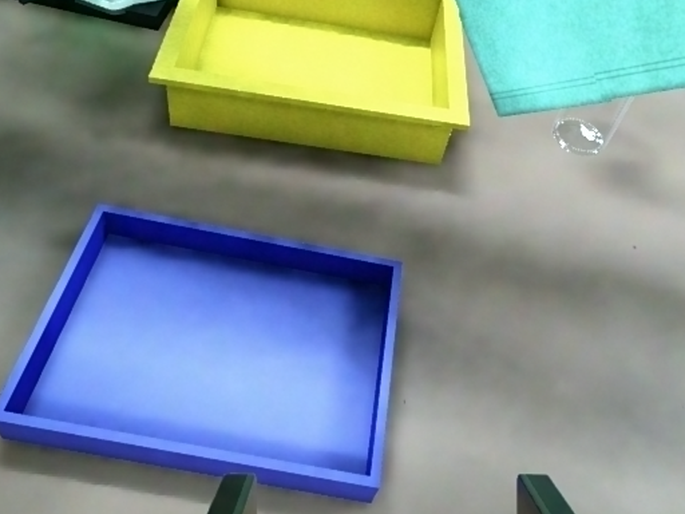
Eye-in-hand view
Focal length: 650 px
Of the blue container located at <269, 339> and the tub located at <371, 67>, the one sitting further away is the tub.
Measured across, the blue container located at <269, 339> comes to 30.5 cm.
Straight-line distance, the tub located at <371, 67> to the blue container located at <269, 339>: 44.5 cm.
